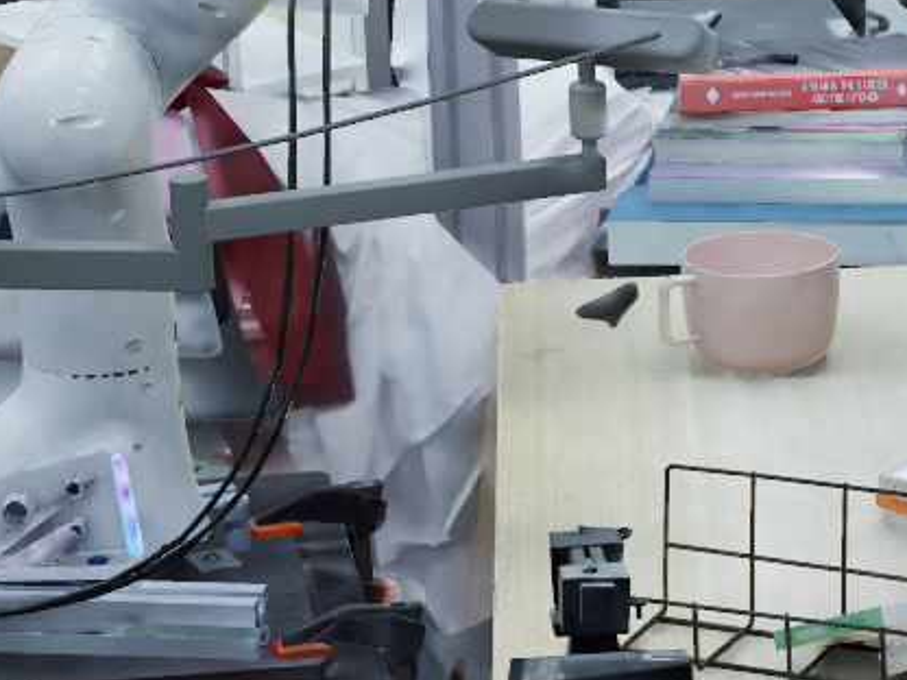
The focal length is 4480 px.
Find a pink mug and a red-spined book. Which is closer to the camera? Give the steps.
Pink mug: at (740, 297), depth ≈ 353.4 cm
Red-spined book: at (857, 83), depth ≈ 400.1 cm
Comparison: 353.4 < 400.1
Answer: pink mug
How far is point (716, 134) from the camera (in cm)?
401.5
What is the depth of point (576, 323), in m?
3.721
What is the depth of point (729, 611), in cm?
294.2
